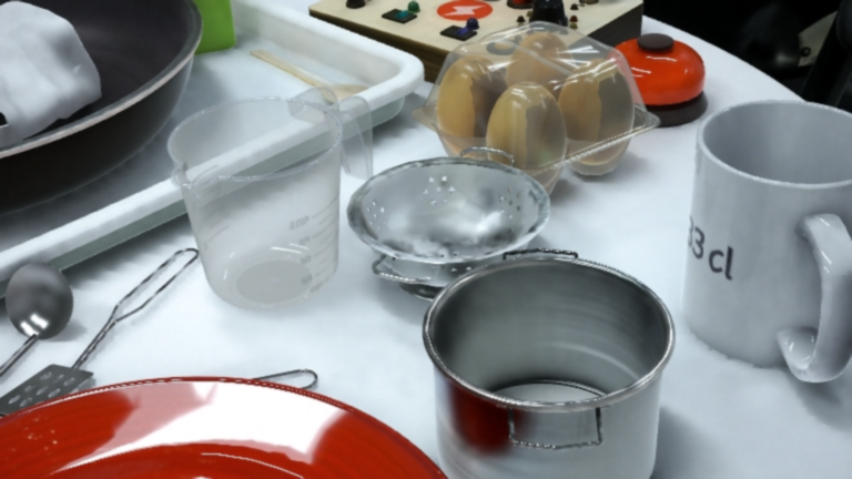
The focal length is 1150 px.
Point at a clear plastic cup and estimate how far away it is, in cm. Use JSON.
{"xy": [267, 251], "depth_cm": 53.8}
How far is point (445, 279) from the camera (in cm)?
54.9
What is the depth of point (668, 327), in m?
0.440
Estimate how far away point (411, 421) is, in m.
0.499
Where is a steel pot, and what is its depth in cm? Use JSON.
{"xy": [531, 386], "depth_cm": 51.3}
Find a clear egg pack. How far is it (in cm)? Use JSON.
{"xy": [567, 97], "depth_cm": 61.7}
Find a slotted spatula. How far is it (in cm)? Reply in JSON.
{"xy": [4, 407], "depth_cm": 50.8}
